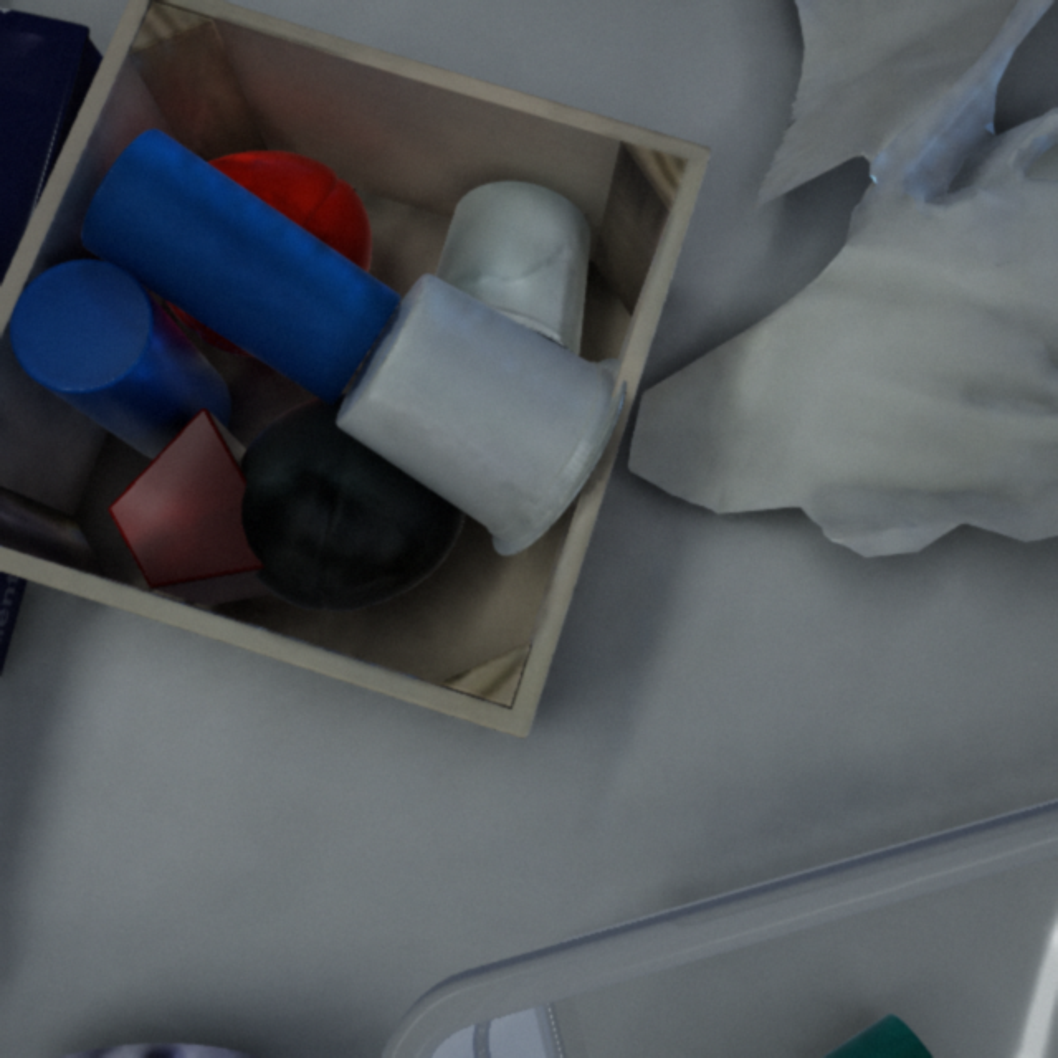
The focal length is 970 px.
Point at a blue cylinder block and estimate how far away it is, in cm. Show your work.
Pixel: (296, 324)
Edges: (198, 320), (273, 208)
Apparent size = √((273 − 198)² + (320 − 208)²) = 135 px
True size ≈ 2.8 cm
Distance = focal length × true size ÷ apparent size = 970 × 2.8 ÷ 135 = 20.1 cm
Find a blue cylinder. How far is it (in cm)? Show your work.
Pixel: (61, 321)
Edges: (75, 408), (168, 315)
Apparent size = √((168 − 75)² + (408 − 315)²) = 132 px
True size ≈ 2.8 cm
Distance = focal length × true size ÷ apparent size = 970 × 2.8 ÷ 132 = 20.6 cm
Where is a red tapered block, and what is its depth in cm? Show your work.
Pixel: (190, 552)
Edges: (115, 522), (241, 500)
Apparent size = √((241 − 115)² + (522 − 500)²) = 128 px
True size ≈ 2.7 cm
Distance = focal length × true size ÷ apparent size = 970 × 2.7 ÷ 128 = 20.5 cm
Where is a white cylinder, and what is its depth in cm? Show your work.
Pixel: (546, 435)
Edges: (433, 491), (530, 329)
Apparent size = √((530 − 433)² + (491 − 329)²) = 189 px
True size ≈ 3.9 cm
Distance = focal length × true size ÷ apparent size = 970 × 3.9 ÷ 189 = 20.0 cm
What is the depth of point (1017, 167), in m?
0.25
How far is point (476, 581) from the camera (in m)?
0.25
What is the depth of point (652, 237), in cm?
22.3
